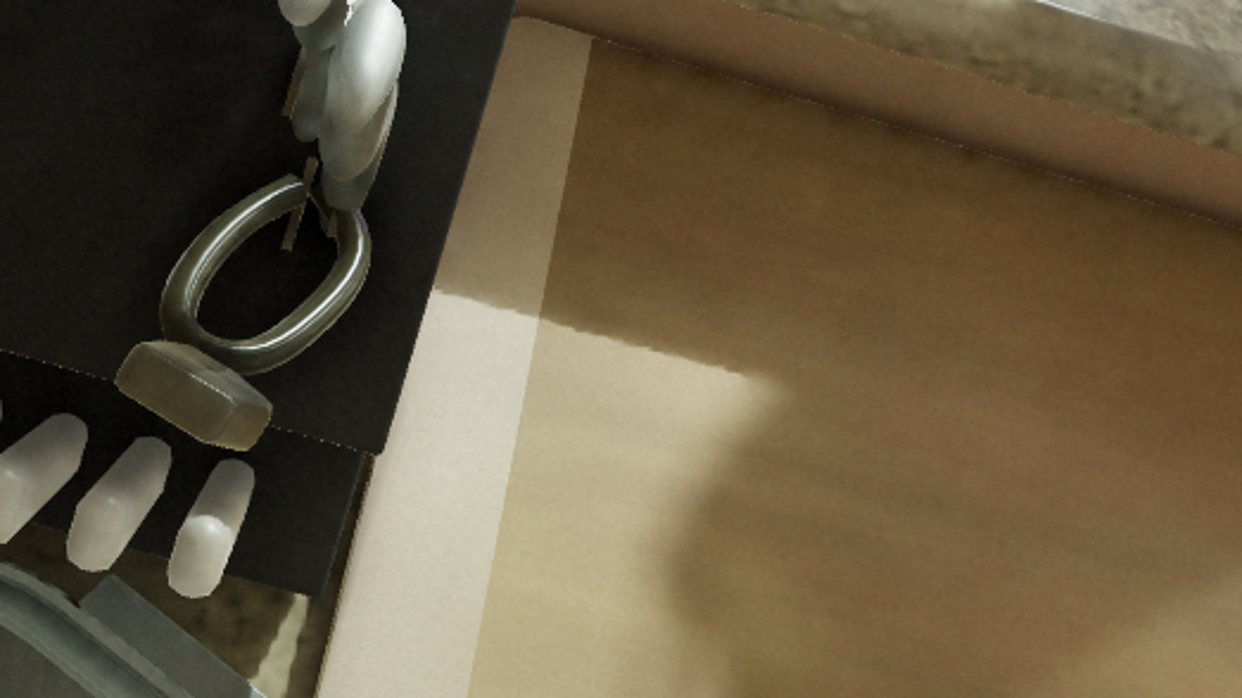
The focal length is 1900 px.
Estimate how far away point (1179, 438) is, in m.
0.63
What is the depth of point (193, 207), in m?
0.40
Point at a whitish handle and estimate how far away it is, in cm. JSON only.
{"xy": [127, 485], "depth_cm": 41.0}
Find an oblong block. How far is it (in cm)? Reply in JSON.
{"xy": [233, 419], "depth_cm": 31.6}
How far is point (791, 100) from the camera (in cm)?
67.6
